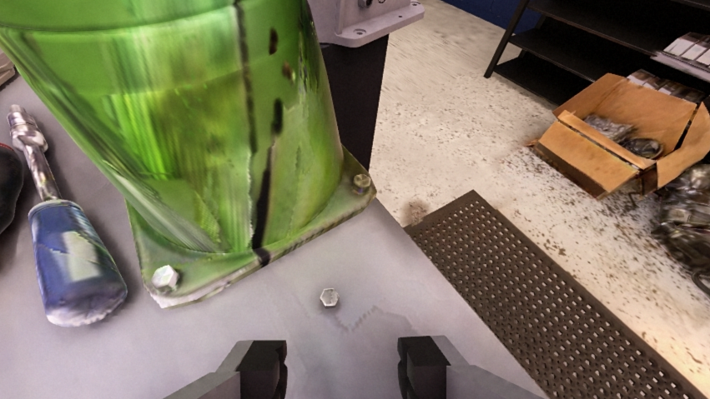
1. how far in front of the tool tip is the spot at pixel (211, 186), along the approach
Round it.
3 cm in the pointing direction.
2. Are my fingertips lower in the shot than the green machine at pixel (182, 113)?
Yes.
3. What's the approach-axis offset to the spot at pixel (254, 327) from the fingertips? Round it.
5 cm ahead.
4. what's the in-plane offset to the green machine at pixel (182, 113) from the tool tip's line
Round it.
Jog 5 cm to the left and 8 cm up.
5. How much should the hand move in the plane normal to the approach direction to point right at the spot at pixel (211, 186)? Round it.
The alignment correction needed for the spot at pixel (211, 186) in the end effector's frame is 6 cm to the left and 6 cm up.
